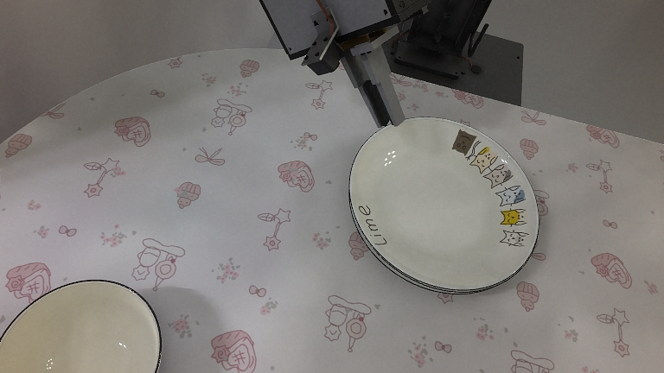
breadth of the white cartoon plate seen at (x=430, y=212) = 20.3 cm
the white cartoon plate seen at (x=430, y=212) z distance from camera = 46.9 cm
